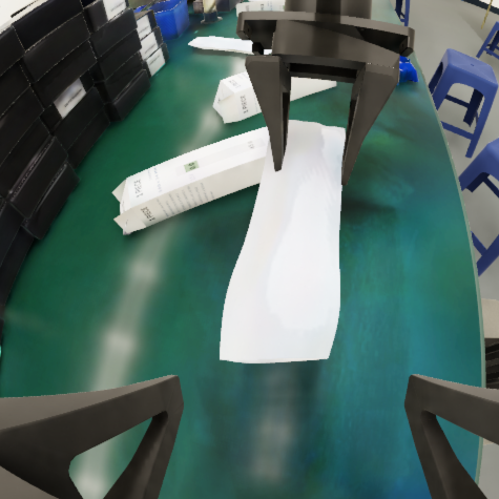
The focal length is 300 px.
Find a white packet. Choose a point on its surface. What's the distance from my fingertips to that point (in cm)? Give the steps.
Where the fingertips would meet: at (294, 396), depth ~ 9.6 cm
White packet: at (300, 267), depth ~ 14.4 cm
Ahead = object depth - fingertip depth = 14.4 - 9.6 = 4.8 cm
Right of the fingertips ~ 0.4 cm
Down from the fingertips ~ -4.3 cm
Total distance = sqrt(ahead**2 + right**2 + down**2) = sqrt(4.8**2 + 0.4**2 + (-4.3)**2) = 6.5 cm
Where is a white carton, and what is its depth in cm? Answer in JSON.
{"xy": [146, 209], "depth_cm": 26.0}
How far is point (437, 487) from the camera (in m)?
0.062
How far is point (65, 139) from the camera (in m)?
0.284
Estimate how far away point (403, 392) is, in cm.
21.6
